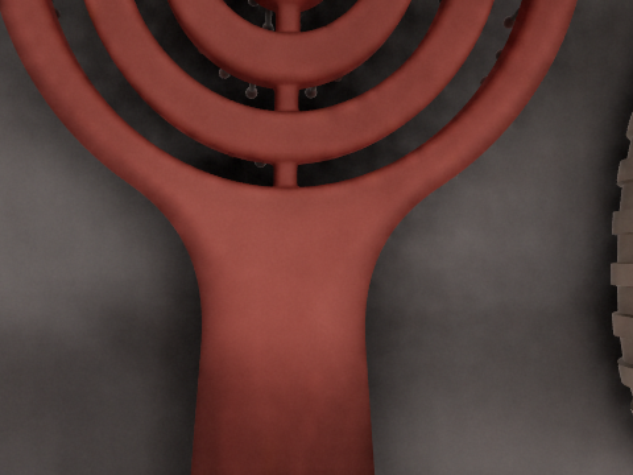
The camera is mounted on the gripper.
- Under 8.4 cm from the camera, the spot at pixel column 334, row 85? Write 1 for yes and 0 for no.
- 0
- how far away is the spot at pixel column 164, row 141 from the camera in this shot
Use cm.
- 14.8 cm.
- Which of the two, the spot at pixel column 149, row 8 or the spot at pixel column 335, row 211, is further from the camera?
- The spot at pixel column 149, row 8.
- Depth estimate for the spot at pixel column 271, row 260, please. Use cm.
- 12.2 cm.
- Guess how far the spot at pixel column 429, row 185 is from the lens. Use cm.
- 12.2 cm.
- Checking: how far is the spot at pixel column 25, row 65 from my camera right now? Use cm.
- 11.2 cm.
